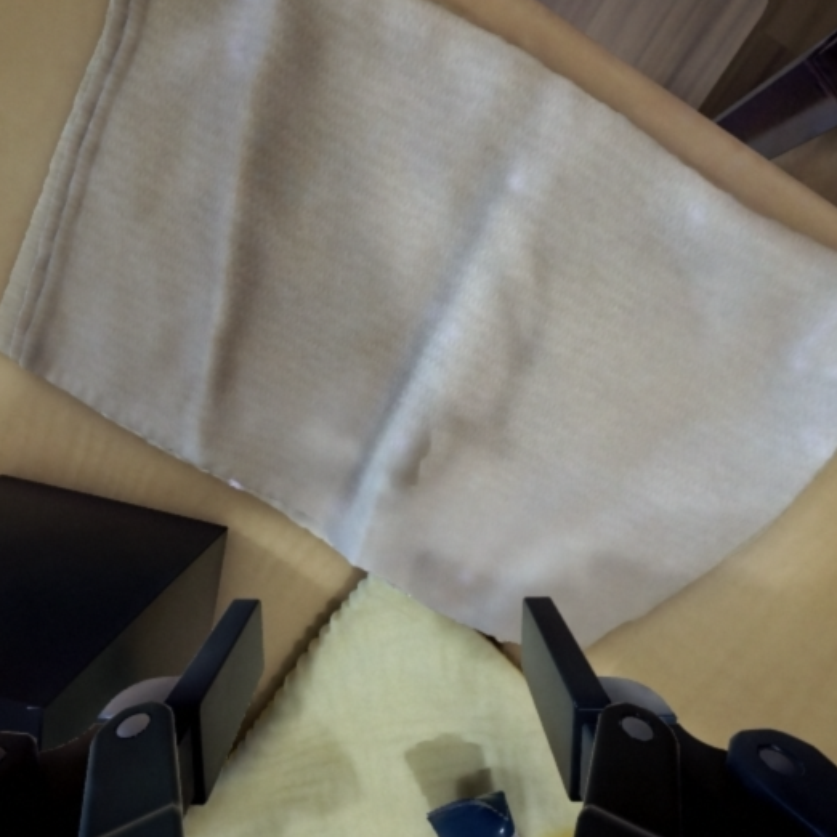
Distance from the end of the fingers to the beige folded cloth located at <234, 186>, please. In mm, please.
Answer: 170
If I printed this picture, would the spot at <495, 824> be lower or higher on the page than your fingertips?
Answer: lower
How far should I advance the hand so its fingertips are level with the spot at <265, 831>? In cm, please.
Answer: 9.4
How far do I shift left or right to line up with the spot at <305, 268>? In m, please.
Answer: left by 0.040
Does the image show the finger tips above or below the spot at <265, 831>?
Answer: above
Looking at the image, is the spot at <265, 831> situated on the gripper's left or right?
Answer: left
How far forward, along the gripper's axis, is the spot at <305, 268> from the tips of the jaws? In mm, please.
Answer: 80
